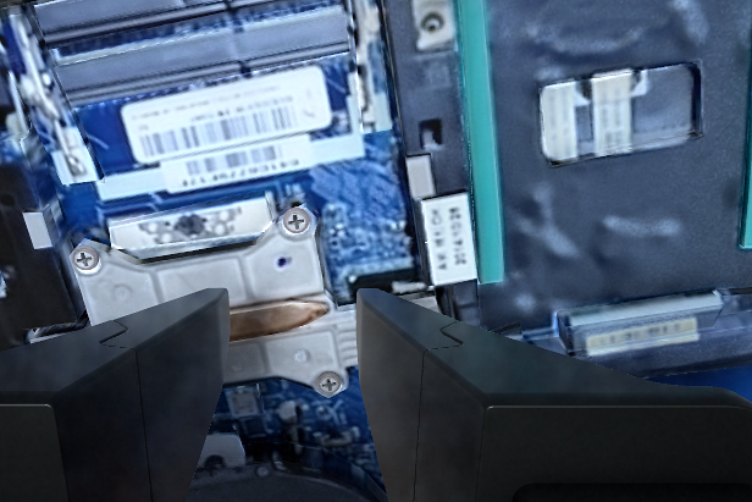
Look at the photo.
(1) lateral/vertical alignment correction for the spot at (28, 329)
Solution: left: 6.7 centimeters, down: 2.5 centimeters
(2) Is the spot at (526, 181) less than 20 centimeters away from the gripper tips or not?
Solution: yes
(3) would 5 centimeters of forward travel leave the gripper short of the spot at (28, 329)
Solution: no
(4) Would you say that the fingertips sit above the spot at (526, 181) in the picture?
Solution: no
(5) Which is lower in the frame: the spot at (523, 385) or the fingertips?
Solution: the spot at (523, 385)
